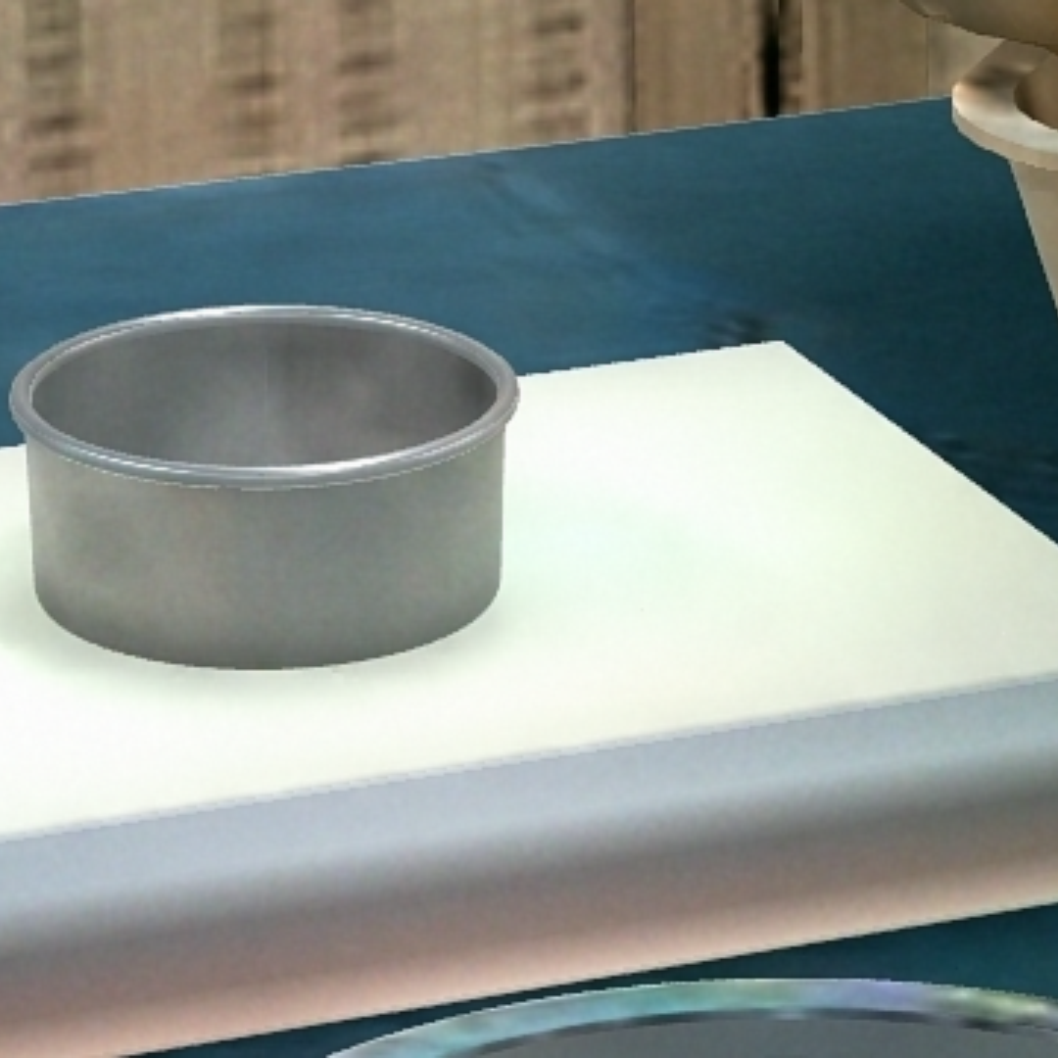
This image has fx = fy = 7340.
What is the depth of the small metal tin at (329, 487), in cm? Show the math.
True size ≈ 4.7 cm
Edge pixels: (29, 487), (502, 487)
Size in the image = 502 − 29 = 473 px
Depth = focal length × true size ÷ size in the image = 7340 × 4.7 ÷ 473 = 72.9 cm
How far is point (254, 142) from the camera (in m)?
1.461
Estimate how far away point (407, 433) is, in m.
0.750
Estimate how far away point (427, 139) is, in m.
1.466
